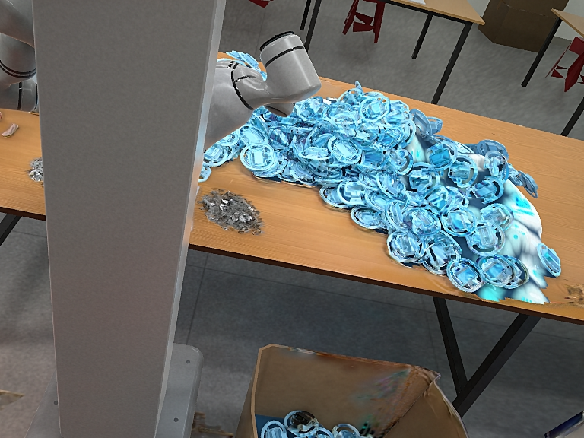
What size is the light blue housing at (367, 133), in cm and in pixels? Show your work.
True size ≈ 8.4 cm
Edges: (355, 129), (382, 139)
Size in the image = √((382 − 355)² + (139 − 129)²) = 29 px
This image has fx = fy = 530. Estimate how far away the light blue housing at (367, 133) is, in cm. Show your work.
Depth = focal length × true size / size in the image = 530 × 8.4 / 29 = 153.5 cm
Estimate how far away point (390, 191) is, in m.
1.498
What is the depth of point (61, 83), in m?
0.711
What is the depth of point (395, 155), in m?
1.551
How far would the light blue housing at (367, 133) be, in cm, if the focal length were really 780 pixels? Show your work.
Depth = focal length × true size / size in the image = 780 × 8.4 / 29 = 225.9 cm
